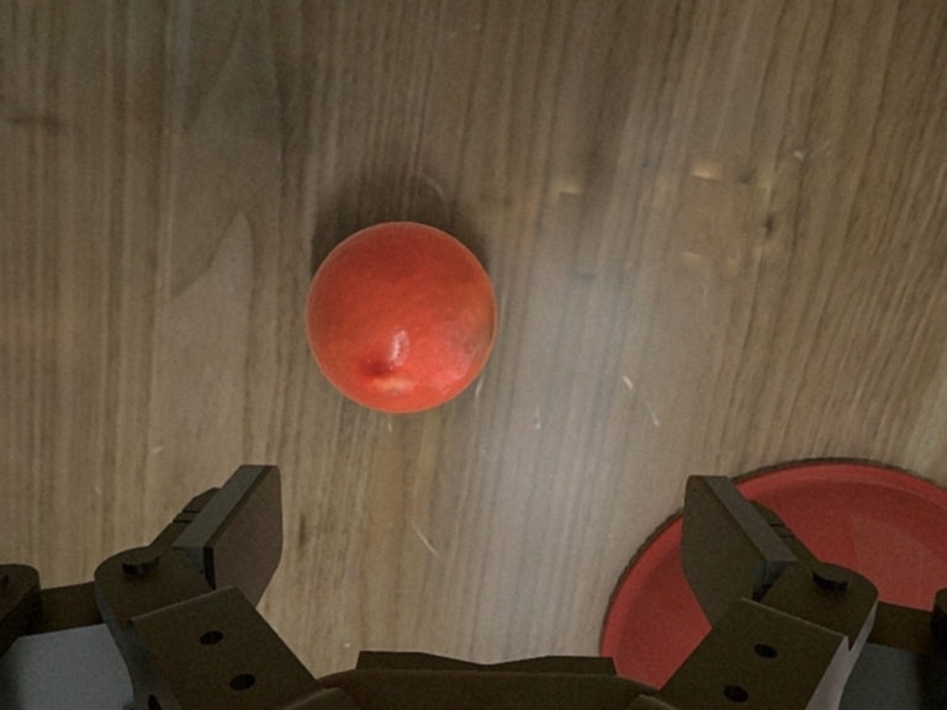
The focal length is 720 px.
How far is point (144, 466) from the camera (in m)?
0.267
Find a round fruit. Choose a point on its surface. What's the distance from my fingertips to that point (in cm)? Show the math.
Where the fingertips would meet: at (482, 502), depth ≈ 15.3 cm
Round fruit: at (426, 338), depth ≈ 19.4 cm
Ahead = object depth - fingertip depth = 19.4 - 15.3 = 4.1 cm
Right of the fingertips ≈ -1.5 cm
Down from the fingertips ≈ -3.6 cm
Distance = √(ahead² + right² + down²) = √(4.1² + (-1.5)² + (-3.6)²) = 5.7 cm
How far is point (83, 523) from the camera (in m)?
0.273
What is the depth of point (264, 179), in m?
0.240
